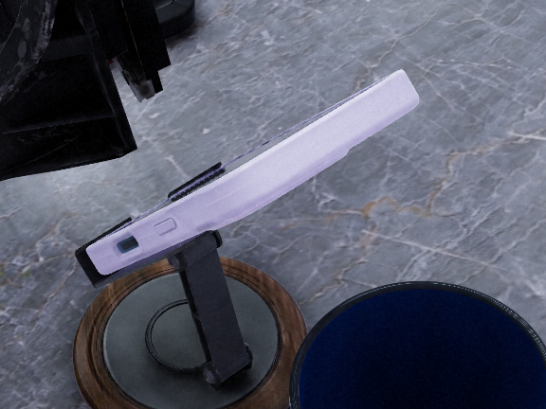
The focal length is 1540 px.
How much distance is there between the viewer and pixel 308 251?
0.661 meters

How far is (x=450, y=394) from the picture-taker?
581 mm

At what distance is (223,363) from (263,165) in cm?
17.3

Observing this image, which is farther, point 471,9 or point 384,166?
point 471,9

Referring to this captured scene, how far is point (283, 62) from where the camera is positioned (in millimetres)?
737

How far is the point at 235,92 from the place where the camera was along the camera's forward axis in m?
0.725

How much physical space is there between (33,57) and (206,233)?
0.291ft

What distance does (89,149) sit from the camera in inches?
22.33

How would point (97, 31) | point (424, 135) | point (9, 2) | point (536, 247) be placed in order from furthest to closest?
point (424, 135) → point (536, 247) → point (9, 2) → point (97, 31)

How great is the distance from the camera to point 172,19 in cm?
74.0

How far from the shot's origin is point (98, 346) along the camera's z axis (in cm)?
61.9

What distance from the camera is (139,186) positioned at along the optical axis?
0.688m

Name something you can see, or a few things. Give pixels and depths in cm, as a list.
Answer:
- phone [230,202]: 43.8 cm

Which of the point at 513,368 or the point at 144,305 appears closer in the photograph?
the point at 513,368

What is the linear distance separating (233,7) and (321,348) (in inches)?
10.74

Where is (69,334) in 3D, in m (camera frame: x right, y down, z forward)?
(-0.084, 0.054, 0.635)

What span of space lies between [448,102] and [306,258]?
11.4 cm

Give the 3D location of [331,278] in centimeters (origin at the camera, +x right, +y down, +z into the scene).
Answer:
(2.5, 3.1, 65.1)
